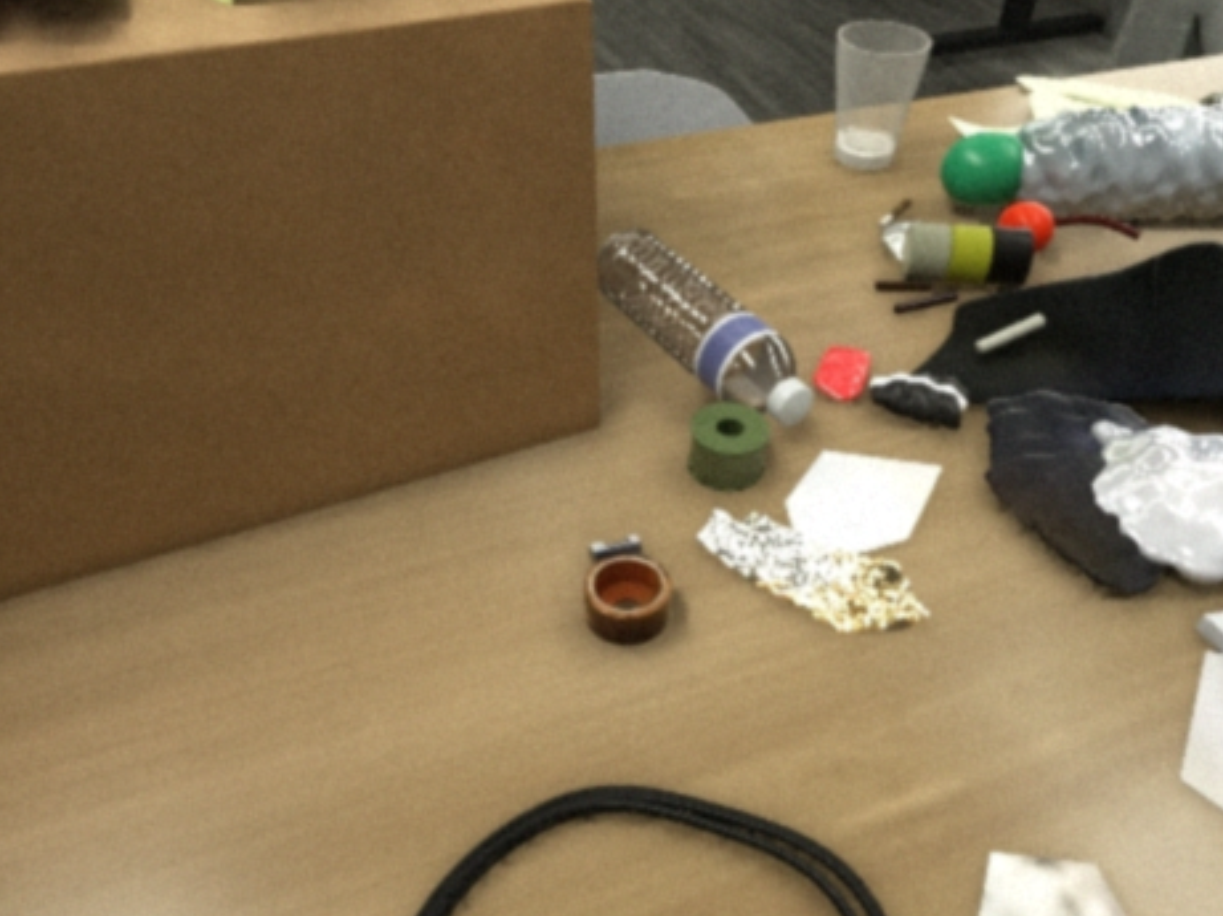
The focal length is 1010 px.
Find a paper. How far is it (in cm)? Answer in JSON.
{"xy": [879, 497], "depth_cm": 63.9}
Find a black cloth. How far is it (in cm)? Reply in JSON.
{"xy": [1192, 309], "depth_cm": 71.3}
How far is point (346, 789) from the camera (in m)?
0.483
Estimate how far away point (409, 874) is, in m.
0.455
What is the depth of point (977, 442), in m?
0.685
